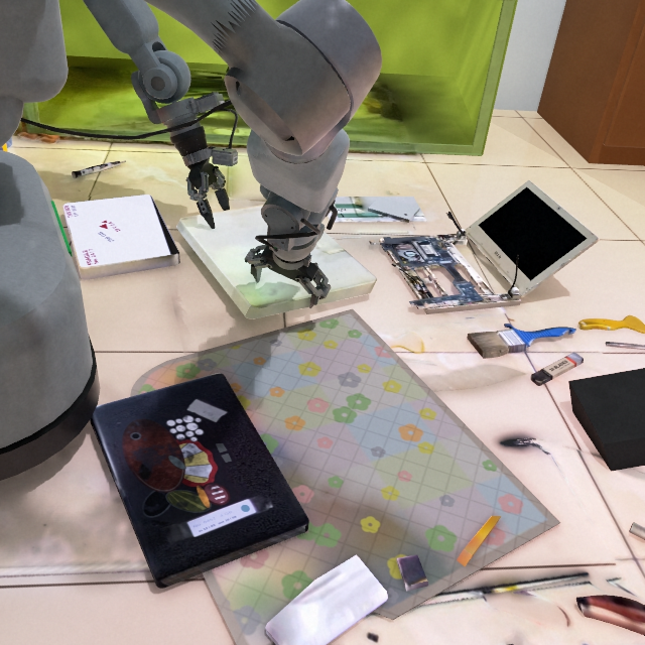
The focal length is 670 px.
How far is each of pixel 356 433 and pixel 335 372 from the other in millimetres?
134

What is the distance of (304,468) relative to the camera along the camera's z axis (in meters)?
0.88

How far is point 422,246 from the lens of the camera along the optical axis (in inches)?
54.11

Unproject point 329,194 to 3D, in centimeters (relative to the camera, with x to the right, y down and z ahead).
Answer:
(0.8, -14.8, 77.1)

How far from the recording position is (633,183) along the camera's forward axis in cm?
178.0

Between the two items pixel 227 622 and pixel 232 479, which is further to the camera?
pixel 232 479

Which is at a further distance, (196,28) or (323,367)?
(323,367)

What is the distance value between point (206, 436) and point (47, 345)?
0.24 m

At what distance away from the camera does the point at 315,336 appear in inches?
44.06

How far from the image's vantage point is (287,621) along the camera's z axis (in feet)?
2.29

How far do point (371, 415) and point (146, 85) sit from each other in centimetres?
74.8

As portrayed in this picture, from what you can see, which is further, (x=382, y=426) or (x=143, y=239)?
(x=143, y=239)

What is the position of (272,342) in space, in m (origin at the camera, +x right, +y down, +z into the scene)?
(-0.082, 0.032, 1.097)

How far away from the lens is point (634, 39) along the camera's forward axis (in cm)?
168.4

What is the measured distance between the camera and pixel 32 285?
0.76 meters

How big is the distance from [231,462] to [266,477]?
0.169 ft

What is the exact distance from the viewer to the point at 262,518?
792mm
